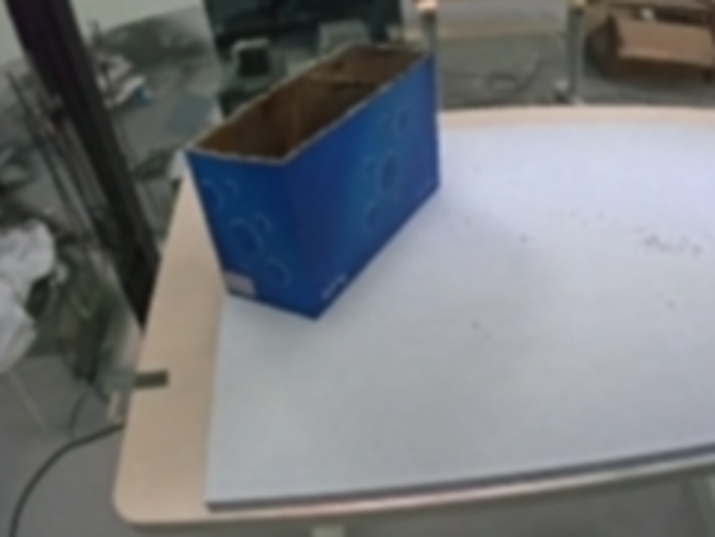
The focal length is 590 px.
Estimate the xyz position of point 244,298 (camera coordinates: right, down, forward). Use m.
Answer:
(-0.105, 0.027, 0.543)

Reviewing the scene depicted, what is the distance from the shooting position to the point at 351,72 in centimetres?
61.4

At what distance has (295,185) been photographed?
0.43 m

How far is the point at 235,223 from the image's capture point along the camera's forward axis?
1.558 ft

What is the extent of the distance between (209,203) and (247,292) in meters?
0.10

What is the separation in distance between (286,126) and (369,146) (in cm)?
9.6

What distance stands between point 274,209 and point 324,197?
0.147 feet

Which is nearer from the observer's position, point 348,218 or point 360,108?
point 360,108

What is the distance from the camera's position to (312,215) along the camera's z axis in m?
0.46

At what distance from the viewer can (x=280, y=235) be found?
1.504 feet

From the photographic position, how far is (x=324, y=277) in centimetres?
50.1

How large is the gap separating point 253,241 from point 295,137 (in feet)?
0.46

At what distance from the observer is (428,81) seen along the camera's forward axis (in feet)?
1.85

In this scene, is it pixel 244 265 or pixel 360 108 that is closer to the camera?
pixel 360 108

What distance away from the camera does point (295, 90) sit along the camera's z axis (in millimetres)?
537

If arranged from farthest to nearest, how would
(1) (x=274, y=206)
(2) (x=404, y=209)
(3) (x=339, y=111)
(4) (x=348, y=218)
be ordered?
(2) (x=404, y=209) → (3) (x=339, y=111) → (4) (x=348, y=218) → (1) (x=274, y=206)

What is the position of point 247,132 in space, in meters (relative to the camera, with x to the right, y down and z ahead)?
(-0.093, -0.121, 0.501)

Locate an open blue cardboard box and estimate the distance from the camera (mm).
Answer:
(268, 167), 415 mm
